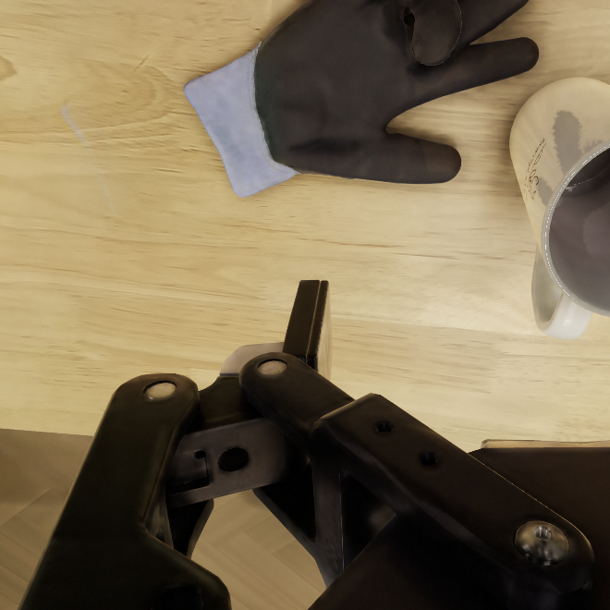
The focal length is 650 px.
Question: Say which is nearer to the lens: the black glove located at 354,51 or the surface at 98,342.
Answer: black glove located at 354,51

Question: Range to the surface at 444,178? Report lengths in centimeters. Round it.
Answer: 36

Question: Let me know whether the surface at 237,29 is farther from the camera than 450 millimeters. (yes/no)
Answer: No.

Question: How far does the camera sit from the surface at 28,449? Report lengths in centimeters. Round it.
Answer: 150

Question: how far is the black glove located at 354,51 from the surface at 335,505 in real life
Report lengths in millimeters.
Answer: 282

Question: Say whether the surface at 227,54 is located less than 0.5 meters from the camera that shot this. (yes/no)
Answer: Yes.

